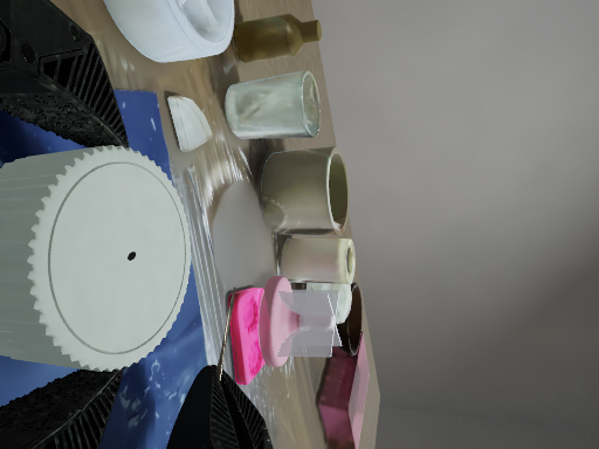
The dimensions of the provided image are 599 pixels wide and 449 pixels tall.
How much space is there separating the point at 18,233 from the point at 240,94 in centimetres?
25.2

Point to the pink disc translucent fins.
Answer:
(298,315)

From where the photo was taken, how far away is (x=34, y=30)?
0.111 m

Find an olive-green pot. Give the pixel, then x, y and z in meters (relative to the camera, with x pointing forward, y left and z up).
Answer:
(319, 190), at (0.405, -0.020, 0.034)

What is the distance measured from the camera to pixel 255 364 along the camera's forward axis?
38.5 centimetres

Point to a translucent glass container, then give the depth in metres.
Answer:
[289,99], 0.333 metres

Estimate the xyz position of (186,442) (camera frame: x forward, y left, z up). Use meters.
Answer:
(0.207, 0.057, -0.110)

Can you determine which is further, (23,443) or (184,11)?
(184,11)

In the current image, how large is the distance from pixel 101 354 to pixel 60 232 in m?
0.048

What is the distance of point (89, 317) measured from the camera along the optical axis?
0.475 feet

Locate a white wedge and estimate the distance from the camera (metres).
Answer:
(191, 129), 0.293 metres

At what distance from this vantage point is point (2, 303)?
0.428ft

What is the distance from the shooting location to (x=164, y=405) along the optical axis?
0.270 m

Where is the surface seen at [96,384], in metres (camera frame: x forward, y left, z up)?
(0.150, 0.074, -0.058)

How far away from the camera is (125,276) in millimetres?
162

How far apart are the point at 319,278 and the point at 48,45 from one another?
382 mm

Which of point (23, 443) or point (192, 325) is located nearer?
point (23, 443)

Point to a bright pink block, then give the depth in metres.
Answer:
(246, 320), 0.369 metres

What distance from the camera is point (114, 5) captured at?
0.229 m

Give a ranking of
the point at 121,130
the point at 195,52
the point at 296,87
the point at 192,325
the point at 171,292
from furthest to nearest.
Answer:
the point at 296,87, the point at 192,325, the point at 195,52, the point at 171,292, the point at 121,130

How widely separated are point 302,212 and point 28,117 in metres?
0.293

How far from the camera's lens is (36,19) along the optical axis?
112 mm
